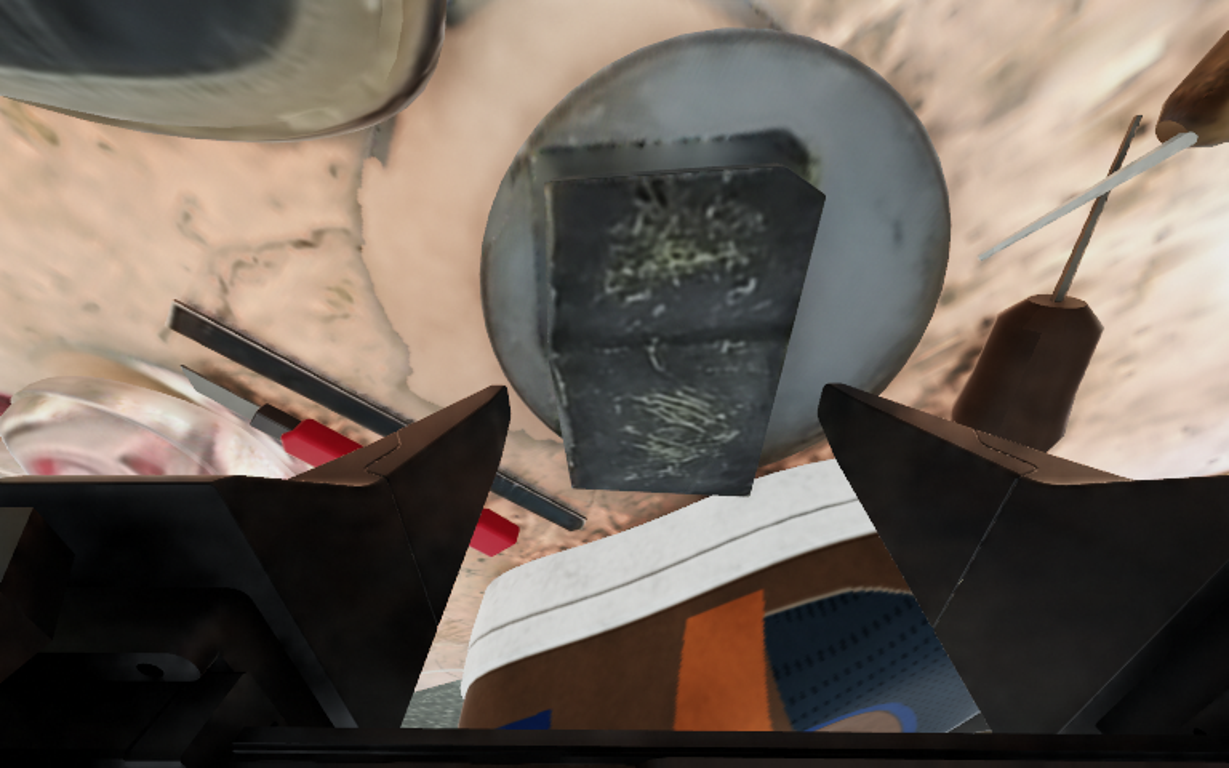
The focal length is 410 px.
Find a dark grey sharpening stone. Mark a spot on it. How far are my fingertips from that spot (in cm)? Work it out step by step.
Where the fingertips would meet: pixel (664, 402), depth ~ 11.4 cm
Dark grey sharpening stone: pixel (637, 352), depth ~ 11.7 cm
Ahead = object depth - fingertip depth = 11.7 - 11.4 = 0.3 cm
Right of the fingertips ~ -0.7 cm
Down from the fingertips ~ -1.4 cm
Total distance = sqrt(ahead**2 + right**2 + down**2) = sqrt(0.3**2 + (-0.7)**2 + (-1.4)**2) = 1.6 cm
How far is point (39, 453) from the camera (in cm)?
13.3
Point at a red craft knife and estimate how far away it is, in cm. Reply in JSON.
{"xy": [269, 420], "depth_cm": 15.4}
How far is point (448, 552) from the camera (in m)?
0.082
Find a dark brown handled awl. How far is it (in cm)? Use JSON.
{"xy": [1029, 352], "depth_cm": 11.4}
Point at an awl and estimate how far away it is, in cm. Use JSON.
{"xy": [1202, 124], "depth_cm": 8.7}
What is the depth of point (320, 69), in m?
0.073
